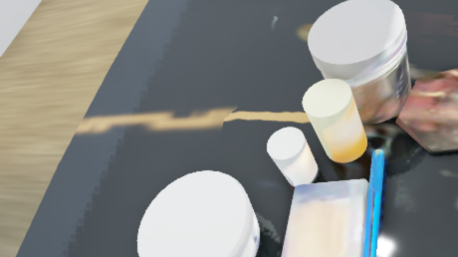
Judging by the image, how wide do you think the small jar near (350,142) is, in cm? Around 4.3 cm
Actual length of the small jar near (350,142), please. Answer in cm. Around 8.7 cm
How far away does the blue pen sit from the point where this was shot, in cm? Around 44.8 cm
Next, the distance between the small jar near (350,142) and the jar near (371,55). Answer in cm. Around 8.7 cm
